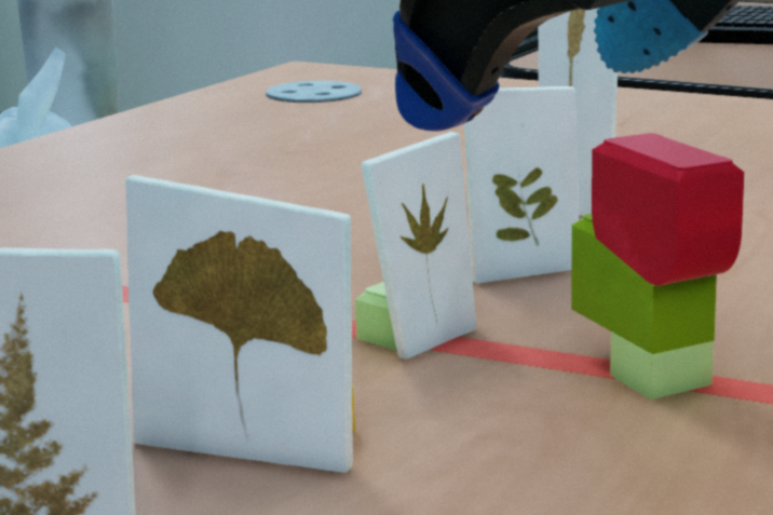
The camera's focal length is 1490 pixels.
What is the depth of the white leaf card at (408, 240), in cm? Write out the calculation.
Real span: about 9.3 cm
Opposite edges: (401, 149), (418, 354)
Apparent span = sqrt((418 - 401)^2 + (354 - 149)^2) = 206 px
Distance from the camera = focal length * real span / apparent span = 1490 * 9.3 / 206 = 67.3 cm
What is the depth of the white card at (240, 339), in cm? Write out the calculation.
Real span: about 10.2 cm
Opposite edges: (237, 194), (243, 458)
Apparent span = sqrt((243 - 237)^2 + (458 - 194)^2) = 264 px
Distance from the camera = focal length * real span / apparent span = 1490 * 10.2 / 264 = 57.6 cm
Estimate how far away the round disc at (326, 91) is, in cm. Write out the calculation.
Real span: about 7.8 cm
Opposite edges: (266, 91), (361, 91)
Apparent span = 361 - 266 = 95 px
Distance from the camera = focal length * real span / apparent span = 1490 * 7.8 / 95 = 122.3 cm
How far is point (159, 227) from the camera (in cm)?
54.6
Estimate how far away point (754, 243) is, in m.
0.830
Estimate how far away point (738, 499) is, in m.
0.532
